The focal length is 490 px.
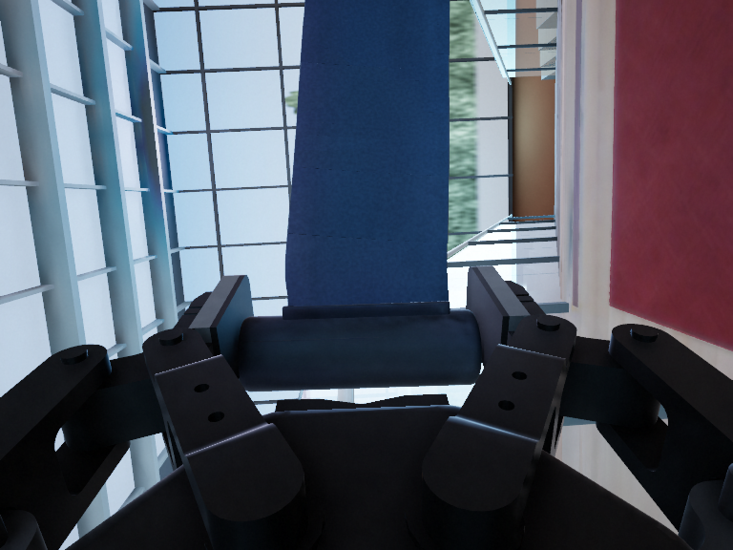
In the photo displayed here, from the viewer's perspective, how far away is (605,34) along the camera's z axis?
1631 millimetres

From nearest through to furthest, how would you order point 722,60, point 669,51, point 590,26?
point 722,60
point 669,51
point 590,26

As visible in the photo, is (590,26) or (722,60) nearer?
(722,60)

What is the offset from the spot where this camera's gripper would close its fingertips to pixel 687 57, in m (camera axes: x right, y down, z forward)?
(0.817, -0.558, 1.094)

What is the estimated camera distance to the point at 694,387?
87 mm

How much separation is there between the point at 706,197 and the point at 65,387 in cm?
144.5

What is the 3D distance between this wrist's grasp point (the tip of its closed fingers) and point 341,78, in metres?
0.07

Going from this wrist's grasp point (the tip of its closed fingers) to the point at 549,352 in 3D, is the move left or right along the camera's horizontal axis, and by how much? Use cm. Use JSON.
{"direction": "right", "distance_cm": 3.9}

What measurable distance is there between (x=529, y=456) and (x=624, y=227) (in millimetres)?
1724

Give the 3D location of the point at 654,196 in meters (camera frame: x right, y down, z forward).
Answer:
(0.827, -0.226, 1.415)

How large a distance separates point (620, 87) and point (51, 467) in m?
1.81

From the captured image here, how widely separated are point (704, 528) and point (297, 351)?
9.4 cm

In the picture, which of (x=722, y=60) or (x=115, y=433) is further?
(x=722, y=60)

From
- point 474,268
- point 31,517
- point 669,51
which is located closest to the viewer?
point 31,517

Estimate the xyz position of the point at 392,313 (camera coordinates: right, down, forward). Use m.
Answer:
(0.008, 0.011, 0.141)

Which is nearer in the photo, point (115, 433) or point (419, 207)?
point (115, 433)

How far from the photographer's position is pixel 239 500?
0.06 m

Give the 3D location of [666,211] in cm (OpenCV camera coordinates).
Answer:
(83.2, -17.6, 136.3)

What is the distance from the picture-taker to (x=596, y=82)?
170.9cm

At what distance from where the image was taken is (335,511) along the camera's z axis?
2.57 inches

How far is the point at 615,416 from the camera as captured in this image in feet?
0.35

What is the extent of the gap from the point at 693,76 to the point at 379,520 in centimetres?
152.0

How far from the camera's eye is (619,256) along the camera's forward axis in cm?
161.2

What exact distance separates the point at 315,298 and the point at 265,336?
1.8 cm

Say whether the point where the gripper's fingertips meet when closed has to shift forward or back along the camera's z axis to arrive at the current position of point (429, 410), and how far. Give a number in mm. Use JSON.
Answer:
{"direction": "back", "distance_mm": 70}

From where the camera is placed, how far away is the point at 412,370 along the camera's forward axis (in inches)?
5.34

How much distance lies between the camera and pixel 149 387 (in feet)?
0.34
